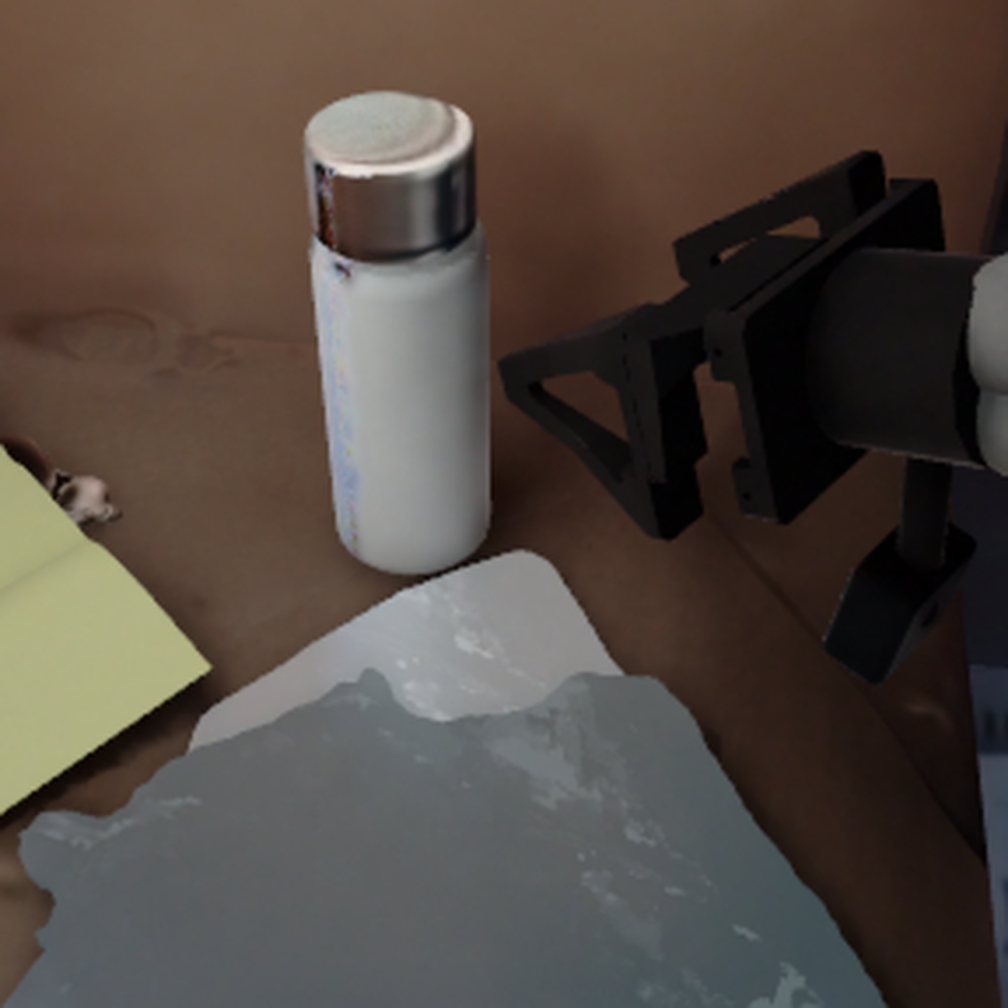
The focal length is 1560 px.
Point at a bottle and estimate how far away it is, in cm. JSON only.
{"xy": [400, 456], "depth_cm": 59.5}
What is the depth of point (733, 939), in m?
0.501
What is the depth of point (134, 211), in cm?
72.1
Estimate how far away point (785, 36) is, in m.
0.621
